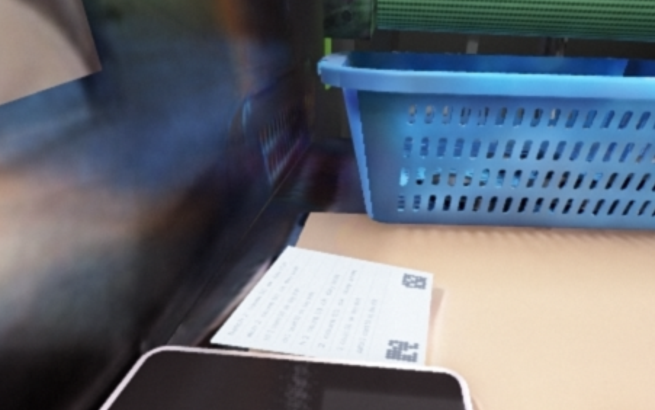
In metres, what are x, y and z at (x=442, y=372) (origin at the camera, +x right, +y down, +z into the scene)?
(0.048, 0.068, 0.148)

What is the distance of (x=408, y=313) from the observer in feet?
0.634

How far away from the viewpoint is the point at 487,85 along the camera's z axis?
0.667ft

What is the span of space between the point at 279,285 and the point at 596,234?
0.791 feet

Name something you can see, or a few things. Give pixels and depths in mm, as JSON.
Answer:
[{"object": "blue plastic basket", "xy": [388, 163], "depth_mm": 255}, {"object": "white paper label", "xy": [327, 290], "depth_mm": 213}]

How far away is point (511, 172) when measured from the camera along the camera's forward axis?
249mm

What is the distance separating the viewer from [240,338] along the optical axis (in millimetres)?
182

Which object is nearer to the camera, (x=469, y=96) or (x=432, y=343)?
(x=432, y=343)

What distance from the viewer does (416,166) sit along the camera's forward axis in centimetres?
25.4

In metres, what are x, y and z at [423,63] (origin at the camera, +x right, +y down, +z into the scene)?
(0.129, -0.188, 0.481)

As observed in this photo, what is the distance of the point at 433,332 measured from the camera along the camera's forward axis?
0.599 feet

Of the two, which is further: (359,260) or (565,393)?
(359,260)

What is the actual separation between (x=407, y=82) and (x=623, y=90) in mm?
124

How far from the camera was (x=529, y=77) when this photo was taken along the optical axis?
0.200m

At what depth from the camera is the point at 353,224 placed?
0.288m

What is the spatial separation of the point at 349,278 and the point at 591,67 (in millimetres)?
471

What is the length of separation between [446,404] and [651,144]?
225 millimetres
